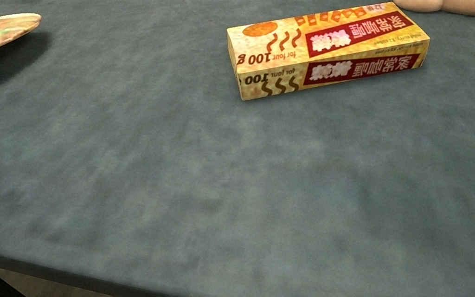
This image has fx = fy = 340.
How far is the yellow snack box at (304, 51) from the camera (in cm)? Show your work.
Real size ≈ 15.3 cm
Edges: (232, 65), (421, 29)
Size in the image = √((421 − 232)² + (65 − 29)²) = 192 px
Depth = focal length × real size / size in the image = 340 × 15.3 / 192 = 27.1 cm
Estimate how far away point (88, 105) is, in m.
0.280
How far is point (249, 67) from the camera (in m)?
0.255
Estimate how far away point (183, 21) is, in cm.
37.0
